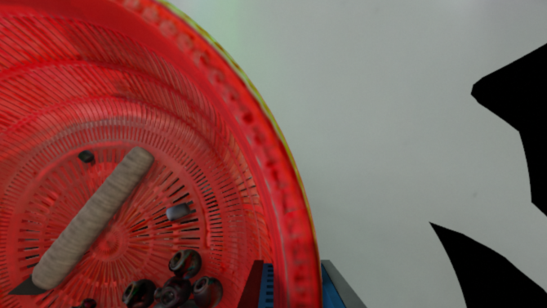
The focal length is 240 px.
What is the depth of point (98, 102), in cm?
15.3
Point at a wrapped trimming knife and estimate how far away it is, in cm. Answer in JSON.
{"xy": [117, 184], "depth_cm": 14.3}
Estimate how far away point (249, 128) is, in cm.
7.7
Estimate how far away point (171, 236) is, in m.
0.153
